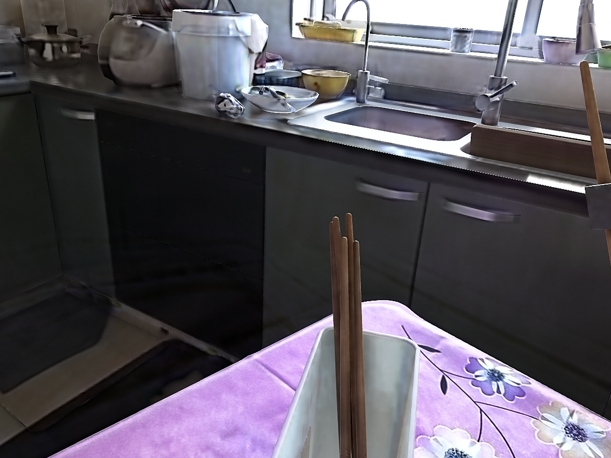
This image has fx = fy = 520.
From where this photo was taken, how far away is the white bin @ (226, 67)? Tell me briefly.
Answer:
143 cm or so.
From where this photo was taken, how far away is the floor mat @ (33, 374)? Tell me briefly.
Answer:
160 cm or so.
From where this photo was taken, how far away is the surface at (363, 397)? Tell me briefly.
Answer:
35 cm or so.
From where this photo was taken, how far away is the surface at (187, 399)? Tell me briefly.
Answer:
51 cm or so.
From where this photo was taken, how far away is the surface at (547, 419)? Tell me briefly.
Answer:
51 cm or so.
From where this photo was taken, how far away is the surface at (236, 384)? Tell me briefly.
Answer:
53 cm or so.
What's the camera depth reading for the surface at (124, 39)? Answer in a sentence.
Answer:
I'd estimate 152 cm.
